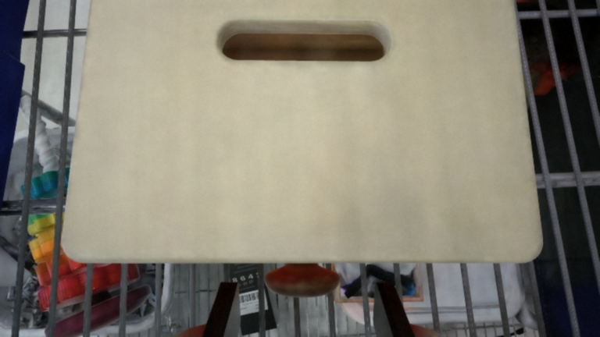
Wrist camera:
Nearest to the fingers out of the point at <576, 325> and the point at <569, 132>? the point at <576, 325>
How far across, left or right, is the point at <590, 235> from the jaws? That's 17.3 cm to the right.
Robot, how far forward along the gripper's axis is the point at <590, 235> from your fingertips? I'd say 6.3 cm.
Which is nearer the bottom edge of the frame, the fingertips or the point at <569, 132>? The fingertips are closer to the bottom edge than the point at <569, 132>.
